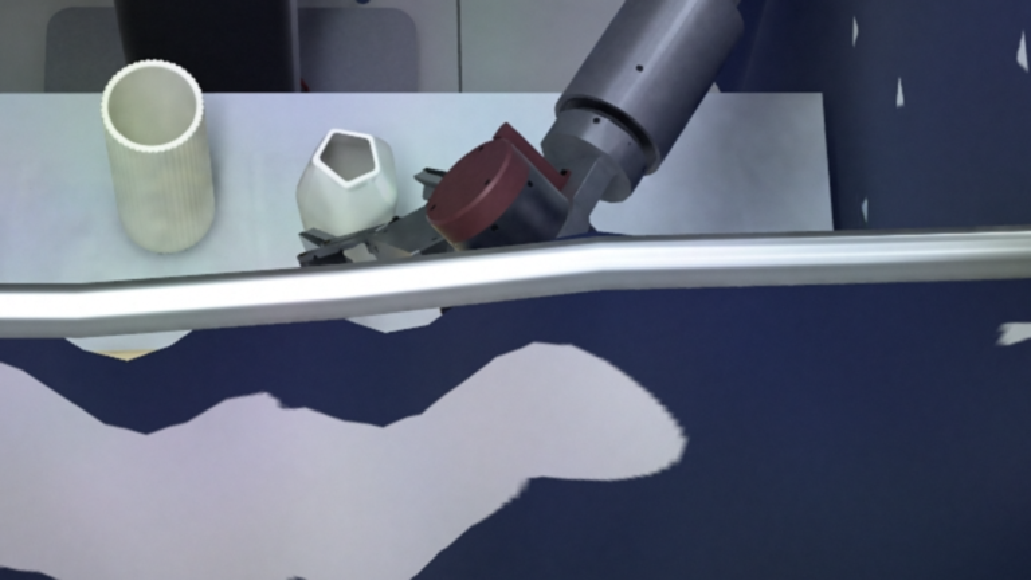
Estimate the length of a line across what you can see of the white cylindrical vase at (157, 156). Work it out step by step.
Actual size ~ 7.6 cm
Opposite edges: (110, 164), (209, 148)
Size in the image = sqrt((209 - 110)**2 + (164 - 148)**2) = 100 px
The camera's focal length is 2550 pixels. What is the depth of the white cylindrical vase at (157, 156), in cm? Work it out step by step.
Distance from the camera = focal length * actual size / size in the image = 2550 * 7.6 / 100 = 193.8 cm
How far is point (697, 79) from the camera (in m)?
1.51
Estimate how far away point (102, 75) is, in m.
2.87
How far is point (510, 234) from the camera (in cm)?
143.5
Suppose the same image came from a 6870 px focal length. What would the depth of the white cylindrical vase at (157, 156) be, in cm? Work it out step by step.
Distance from the camera = focal length * actual size / size in the image = 6870 * 7.6 / 100 = 522.1 cm
